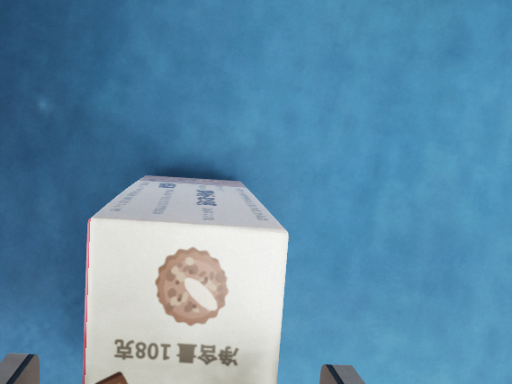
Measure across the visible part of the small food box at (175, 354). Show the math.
Real span ≈ 4.7 cm
Opposite edges: (83, 349), (278, 361)
Span in the image = √((278 − 83)² + (361 − 349)²) = 195 px
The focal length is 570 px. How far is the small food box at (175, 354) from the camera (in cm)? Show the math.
Distance from the camera = focal length × real span ÷ span in the image = 570 × 4.7 ÷ 195 = 13.7 cm
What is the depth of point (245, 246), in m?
0.13
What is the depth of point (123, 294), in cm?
13.6
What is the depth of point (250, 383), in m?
0.14
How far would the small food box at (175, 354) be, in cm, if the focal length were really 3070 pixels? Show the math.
Distance from the camera = focal length × real span ÷ span in the image = 3070 × 4.7 ÷ 195 = 74.0 cm
